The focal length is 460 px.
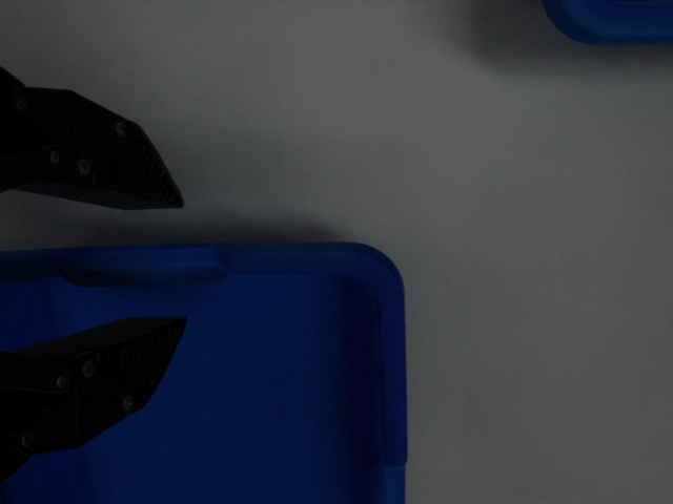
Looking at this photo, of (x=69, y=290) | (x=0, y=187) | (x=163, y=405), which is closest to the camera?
(x=0, y=187)

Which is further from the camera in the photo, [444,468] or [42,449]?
[444,468]

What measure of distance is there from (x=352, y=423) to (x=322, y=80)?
21.4 cm

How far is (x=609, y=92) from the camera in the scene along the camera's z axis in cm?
25.2

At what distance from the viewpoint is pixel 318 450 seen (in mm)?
320

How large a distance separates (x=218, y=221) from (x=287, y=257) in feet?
0.32

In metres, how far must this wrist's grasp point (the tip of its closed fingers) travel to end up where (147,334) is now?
0.04

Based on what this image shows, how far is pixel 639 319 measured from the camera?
0.951 ft

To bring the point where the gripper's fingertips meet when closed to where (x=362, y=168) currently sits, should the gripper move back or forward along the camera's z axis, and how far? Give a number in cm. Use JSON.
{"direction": "forward", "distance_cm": 7.3}

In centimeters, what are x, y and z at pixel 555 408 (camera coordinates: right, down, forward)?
(14.8, 10.6, 30.9)

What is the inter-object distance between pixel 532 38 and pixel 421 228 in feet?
0.39

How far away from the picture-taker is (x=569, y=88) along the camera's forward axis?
252 mm

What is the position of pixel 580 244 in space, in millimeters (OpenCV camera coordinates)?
(147, -5, 277)

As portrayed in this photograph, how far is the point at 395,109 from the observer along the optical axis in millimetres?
257

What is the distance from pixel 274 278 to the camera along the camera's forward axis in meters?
0.28

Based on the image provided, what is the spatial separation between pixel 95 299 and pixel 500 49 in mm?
282

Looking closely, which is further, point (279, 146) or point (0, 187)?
point (279, 146)

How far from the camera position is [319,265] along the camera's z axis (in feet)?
0.65

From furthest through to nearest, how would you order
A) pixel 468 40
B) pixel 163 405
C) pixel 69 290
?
1. pixel 163 405
2. pixel 69 290
3. pixel 468 40

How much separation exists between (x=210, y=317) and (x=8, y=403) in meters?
0.18

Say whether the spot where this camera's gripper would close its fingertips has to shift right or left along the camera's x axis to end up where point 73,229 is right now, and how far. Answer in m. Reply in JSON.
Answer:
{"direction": "left", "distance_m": 0.087}

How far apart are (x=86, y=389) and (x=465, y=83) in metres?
0.23

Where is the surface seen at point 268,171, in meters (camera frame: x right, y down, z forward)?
(-0.040, -0.047, 0.268)

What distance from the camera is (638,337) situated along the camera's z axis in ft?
0.96

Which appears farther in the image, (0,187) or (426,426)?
(426,426)

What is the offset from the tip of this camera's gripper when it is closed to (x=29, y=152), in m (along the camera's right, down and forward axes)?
(0.005, -0.027, -0.088)

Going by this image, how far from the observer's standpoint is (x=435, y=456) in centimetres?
32.2
